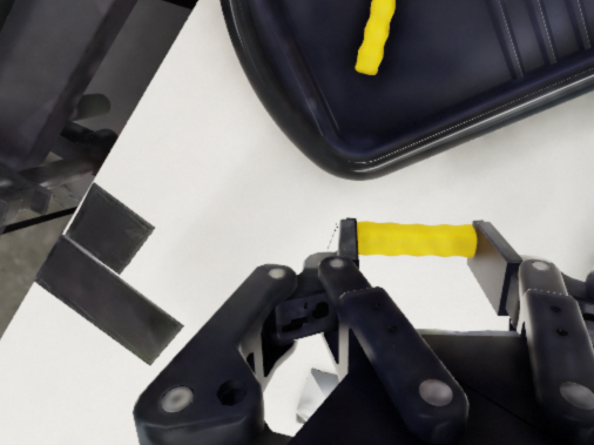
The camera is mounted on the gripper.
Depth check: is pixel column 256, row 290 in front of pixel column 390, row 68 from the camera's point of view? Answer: Yes
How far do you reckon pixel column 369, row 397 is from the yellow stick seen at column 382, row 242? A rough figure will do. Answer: 0.09 meters
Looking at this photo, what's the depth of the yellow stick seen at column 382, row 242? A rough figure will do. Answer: 0.16 meters
